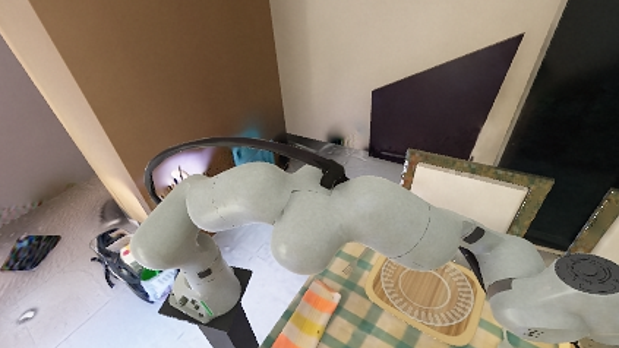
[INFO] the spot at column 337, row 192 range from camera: 0.463 meters
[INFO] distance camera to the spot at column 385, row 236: 0.412 meters
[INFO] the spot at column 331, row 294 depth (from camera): 0.805 meters
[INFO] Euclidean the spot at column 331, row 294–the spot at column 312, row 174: 0.473 meters
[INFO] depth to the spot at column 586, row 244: 0.776 meters
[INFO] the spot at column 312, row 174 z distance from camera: 0.494 meters
